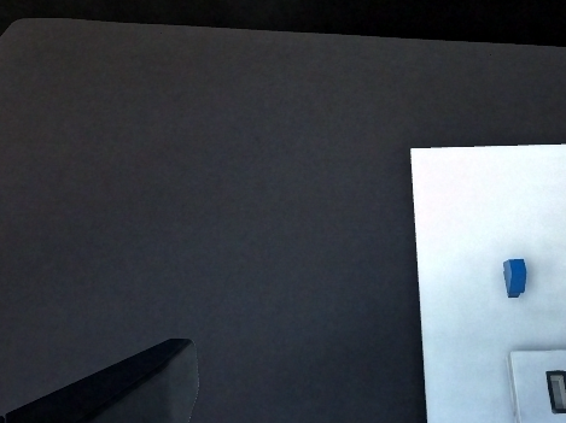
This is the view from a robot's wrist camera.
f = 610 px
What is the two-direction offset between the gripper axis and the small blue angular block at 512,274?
Right 6.6 centimeters; down 8.2 centimeters.
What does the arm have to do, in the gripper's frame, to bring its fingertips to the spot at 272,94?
Left 10.5 centimeters; up 1.1 centimeters; forward 40.8 centimeters.
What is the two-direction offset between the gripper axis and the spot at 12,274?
Left 26.5 centimeters; down 9.9 centimeters.
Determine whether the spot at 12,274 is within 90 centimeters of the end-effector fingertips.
Yes.
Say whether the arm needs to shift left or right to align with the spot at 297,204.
Left.
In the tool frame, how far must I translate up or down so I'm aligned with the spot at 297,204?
Down 5.9 centimeters.
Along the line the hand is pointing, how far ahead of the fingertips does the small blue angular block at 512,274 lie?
25.5 centimeters.
